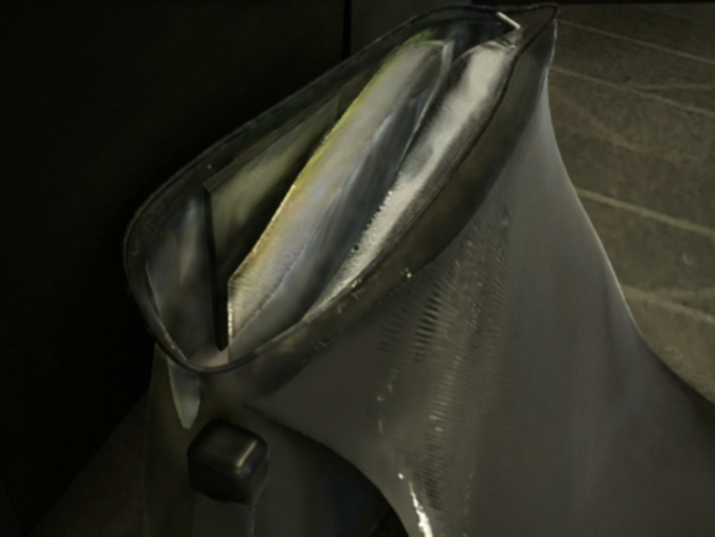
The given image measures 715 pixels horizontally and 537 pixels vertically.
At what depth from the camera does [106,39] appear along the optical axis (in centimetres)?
44.0

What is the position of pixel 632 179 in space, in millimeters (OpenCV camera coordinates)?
(273, -88, 931)

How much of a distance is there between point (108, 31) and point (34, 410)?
7.81 inches

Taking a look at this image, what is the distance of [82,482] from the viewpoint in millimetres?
672

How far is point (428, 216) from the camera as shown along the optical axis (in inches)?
21.68

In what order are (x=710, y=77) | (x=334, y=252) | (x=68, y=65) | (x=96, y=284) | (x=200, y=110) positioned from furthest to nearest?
(x=710, y=77), (x=334, y=252), (x=200, y=110), (x=96, y=284), (x=68, y=65)

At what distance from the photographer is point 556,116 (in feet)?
3.282

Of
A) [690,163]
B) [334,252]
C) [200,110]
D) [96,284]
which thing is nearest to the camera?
[96,284]

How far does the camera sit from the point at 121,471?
680 mm

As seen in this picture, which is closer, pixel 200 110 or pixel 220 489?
pixel 220 489

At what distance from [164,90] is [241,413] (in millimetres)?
178

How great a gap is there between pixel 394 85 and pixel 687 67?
591 millimetres

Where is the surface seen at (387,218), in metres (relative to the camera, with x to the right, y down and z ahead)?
(0.018, -0.030, 0.563)

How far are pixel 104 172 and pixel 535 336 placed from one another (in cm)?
29.5

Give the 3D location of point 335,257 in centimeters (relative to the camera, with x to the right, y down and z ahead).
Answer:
(-1.4, -0.7, 60.1)

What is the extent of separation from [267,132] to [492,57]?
0.633 ft

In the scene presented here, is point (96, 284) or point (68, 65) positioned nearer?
point (68, 65)

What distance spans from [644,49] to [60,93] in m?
0.852

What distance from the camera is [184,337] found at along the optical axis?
1.912 ft

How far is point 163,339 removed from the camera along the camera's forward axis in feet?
1.458

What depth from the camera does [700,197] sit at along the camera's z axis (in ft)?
3.008

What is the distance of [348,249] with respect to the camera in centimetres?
62.0

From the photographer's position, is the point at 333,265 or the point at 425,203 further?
the point at 333,265
